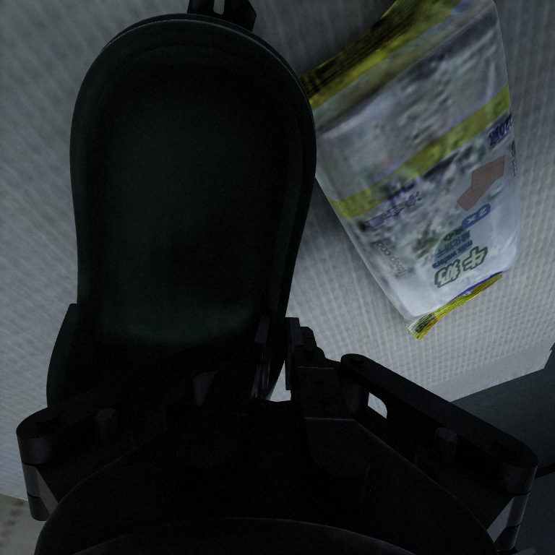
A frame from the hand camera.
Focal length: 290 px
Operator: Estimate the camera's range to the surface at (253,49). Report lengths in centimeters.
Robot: about 8.3 centimeters
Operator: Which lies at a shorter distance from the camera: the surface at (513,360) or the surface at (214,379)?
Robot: the surface at (214,379)
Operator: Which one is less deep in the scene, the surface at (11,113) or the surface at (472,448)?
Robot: the surface at (472,448)
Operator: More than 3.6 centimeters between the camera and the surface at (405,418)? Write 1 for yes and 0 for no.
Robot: 1
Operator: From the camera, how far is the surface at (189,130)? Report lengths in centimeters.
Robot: about 10.4 centimeters
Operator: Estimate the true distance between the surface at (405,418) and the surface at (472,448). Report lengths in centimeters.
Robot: about 1.8 centimeters
